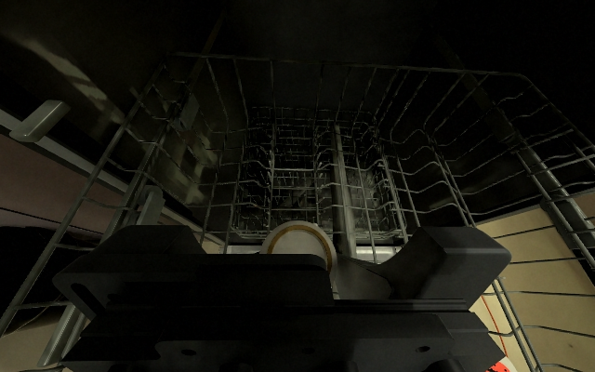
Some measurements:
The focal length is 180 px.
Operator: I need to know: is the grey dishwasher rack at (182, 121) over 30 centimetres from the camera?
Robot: no
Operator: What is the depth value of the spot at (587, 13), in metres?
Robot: 0.212 metres
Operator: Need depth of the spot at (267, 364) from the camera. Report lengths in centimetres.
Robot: 3.2 centimetres
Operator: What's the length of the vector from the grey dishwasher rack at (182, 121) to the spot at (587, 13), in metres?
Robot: 0.514 metres
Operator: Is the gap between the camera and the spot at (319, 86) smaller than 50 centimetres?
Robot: yes
